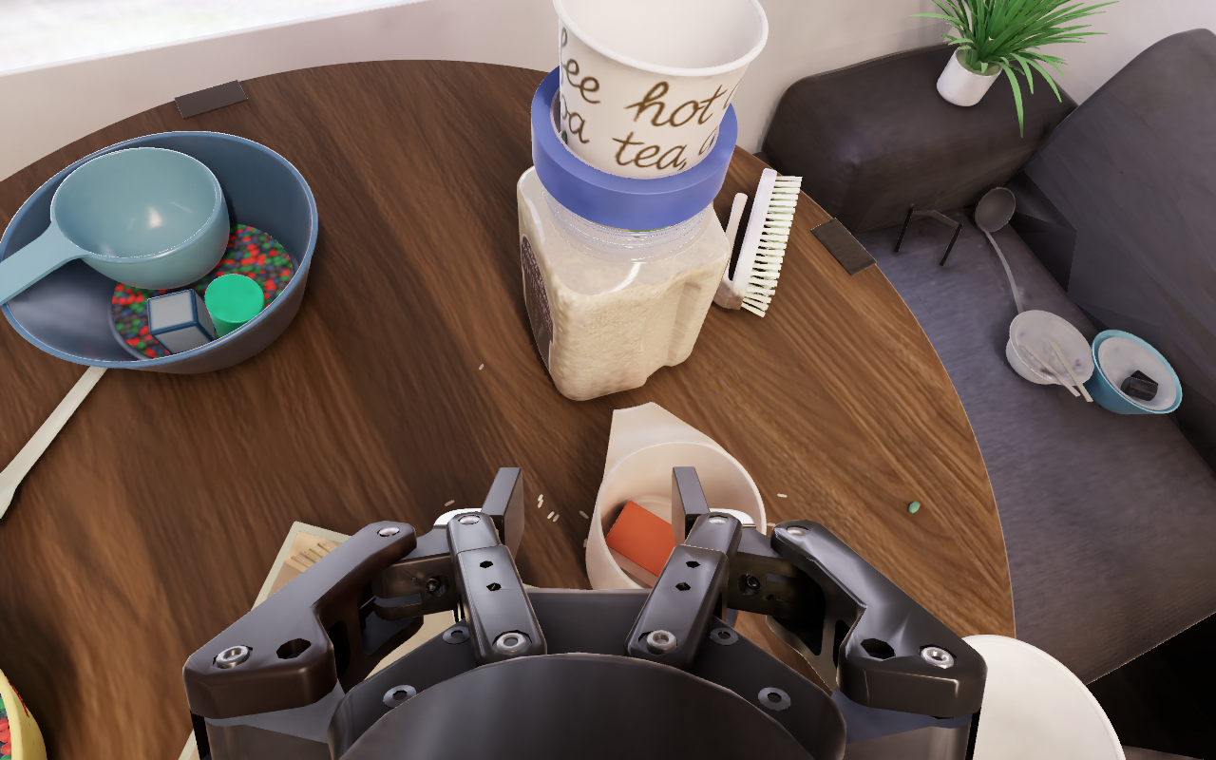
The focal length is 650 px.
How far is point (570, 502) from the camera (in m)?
0.40
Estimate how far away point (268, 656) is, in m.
0.11
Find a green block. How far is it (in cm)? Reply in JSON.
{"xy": [221, 294], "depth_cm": 36.1}
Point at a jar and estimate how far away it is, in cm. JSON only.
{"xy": [576, 272], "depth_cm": 32.6}
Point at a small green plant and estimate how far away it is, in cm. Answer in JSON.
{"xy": [998, 36], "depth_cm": 118.1}
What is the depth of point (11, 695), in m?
0.27
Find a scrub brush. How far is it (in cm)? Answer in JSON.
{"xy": [750, 244], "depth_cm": 46.1}
